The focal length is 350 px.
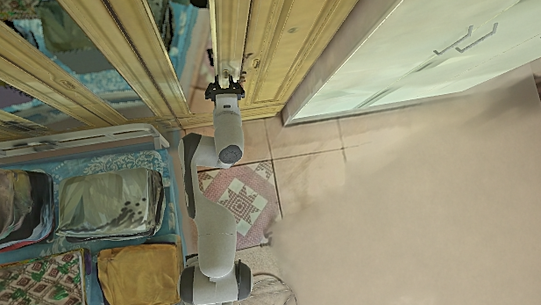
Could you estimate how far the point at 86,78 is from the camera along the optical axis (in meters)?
1.12

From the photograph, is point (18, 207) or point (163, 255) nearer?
point (18, 207)

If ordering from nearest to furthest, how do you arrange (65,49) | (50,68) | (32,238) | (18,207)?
(65,49), (50,68), (18,207), (32,238)

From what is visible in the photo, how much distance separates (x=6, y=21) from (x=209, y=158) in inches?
22.24

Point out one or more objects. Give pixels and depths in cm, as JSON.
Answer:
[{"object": "folded patterned cloth", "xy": [12, 286], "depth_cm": 148.9}]

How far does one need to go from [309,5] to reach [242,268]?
76.0cm

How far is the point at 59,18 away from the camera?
76.5 centimetres

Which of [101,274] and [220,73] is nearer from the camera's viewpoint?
[220,73]

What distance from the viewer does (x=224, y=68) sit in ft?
3.86

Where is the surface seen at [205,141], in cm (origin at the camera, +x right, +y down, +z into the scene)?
(-19.5, -3.3, 107.0)

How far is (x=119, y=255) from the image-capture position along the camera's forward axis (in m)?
1.61

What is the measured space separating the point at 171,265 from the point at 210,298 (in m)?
0.68

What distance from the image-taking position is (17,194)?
1411 millimetres

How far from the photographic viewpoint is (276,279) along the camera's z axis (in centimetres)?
216.7

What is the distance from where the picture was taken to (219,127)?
1040mm

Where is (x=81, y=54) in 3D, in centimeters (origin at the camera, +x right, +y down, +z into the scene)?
(-50.2, -26.2, 95.5)

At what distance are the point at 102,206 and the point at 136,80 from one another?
52.3cm
